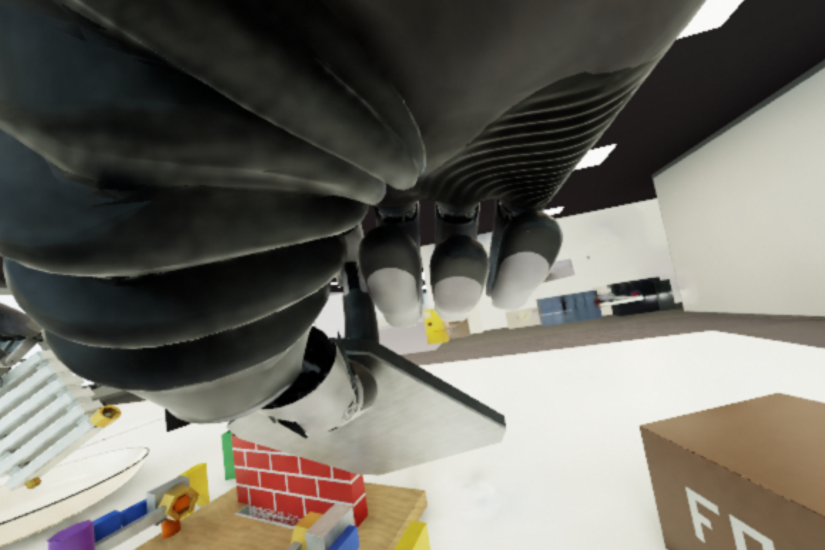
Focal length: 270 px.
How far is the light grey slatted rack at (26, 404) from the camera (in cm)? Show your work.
True size ≈ 12.1 cm
Edges: (2, 376), (69, 455)
Size in pixels = √((69 − 2)² + (455 − 376)²) = 104 px
Depth = focal length × true size / size in pixels = 270 × 12.1 / 104 = 31.4 cm
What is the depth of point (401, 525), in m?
0.21
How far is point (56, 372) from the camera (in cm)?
33.5
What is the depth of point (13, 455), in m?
0.32
